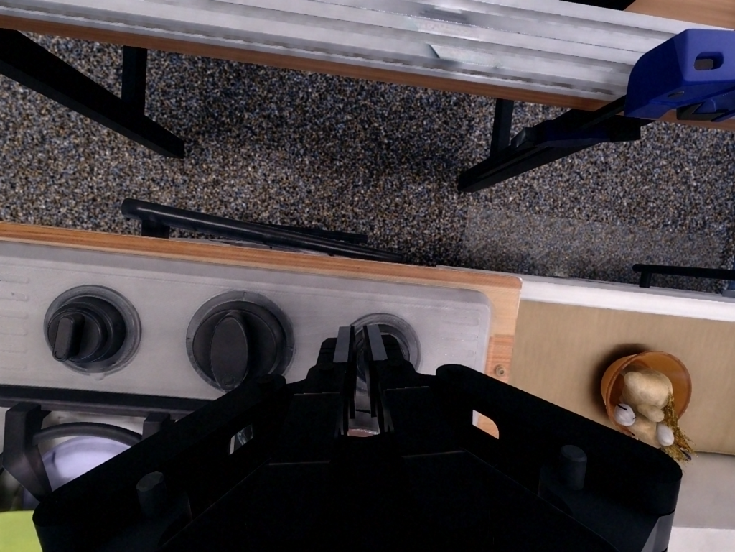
Q: Please tell me the depth of the stuffed toy at 652,414 as seen from the camera. In metres, please.
A: 0.286
Q: What distance separates the stove knob at 85,320 from the camera? In metres, please.
A: 0.177
Q: What is the distance between the camera and the spot at pixel 716,318? In metres, please.
A: 0.249
Q: What depth does the camera see the spot at pixel 49,297 at? In metres, please.
A: 0.189
